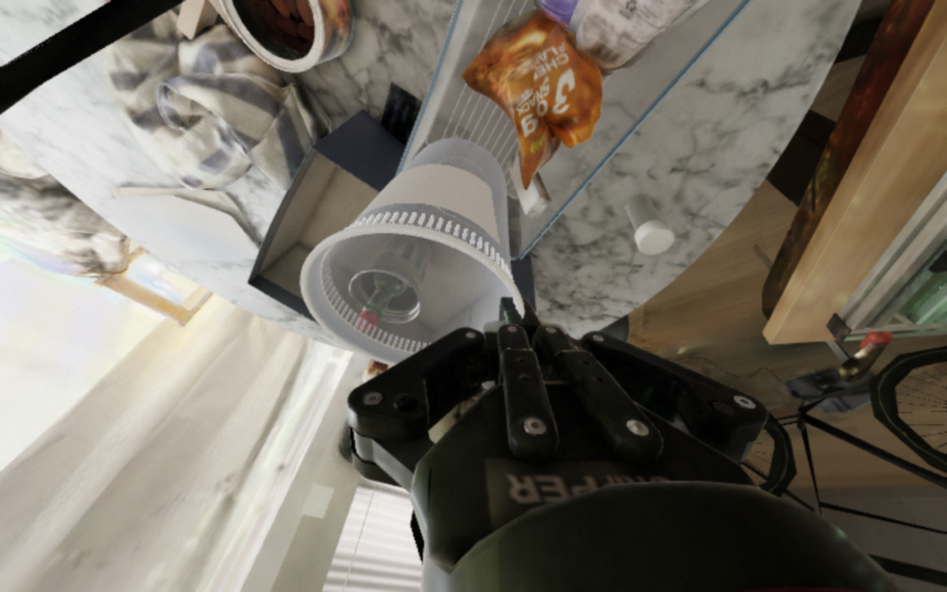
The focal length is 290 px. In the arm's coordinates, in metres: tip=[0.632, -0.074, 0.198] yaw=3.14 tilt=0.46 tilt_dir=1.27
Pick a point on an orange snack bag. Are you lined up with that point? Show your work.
Orange snack bag: at (545, 111)
Spot straight below the gripper: (521, 143)
Offset right in the picture ≈ 0.013 m
Offset up in the picture ≈ 0.055 m
Picture right, in the arm's axes = (cos(yaw), sin(yaw)) = (cos(3.14), sin(3.14)) = (-1.000, 0.002)
Picture up, in the arm's axes = (-sin(yaw), cos(yaw)) = (-0.002, -1.000)
Move = offset right · picture right + offset up · picture up = 0.013 · (-1.000, 0.002) + 0.055 · (-0.002, -1.000) = (-0.013, -0.055) m
Goal = tip + move = (0.632, -0.074) + (-0.013, -0.055) = (0.619, -0.129) m
Distance to move = √((-0.013)² + (-0.055)²) = 0.057 m
Lined up (within 0.02 m)? 0.057 ≥ 0.02, so no
